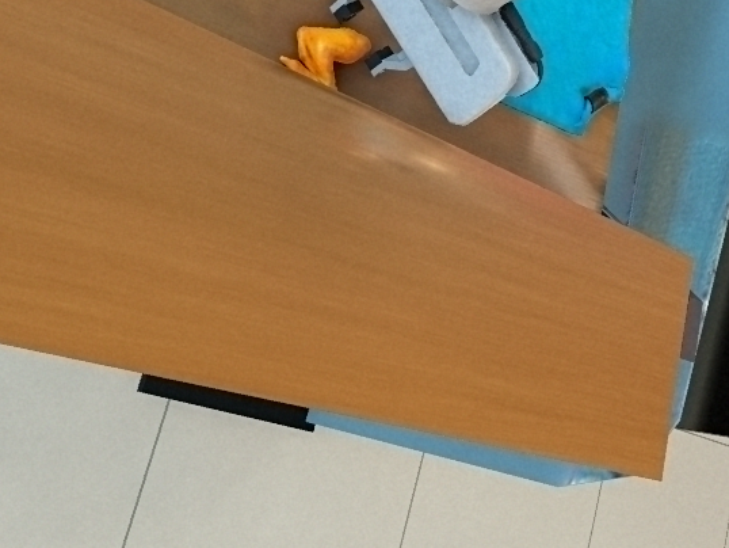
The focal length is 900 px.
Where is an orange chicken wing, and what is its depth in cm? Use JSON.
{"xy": [342, 45], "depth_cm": 69.9}
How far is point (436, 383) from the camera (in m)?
0.627
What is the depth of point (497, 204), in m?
0.666
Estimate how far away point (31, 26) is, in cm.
46.5
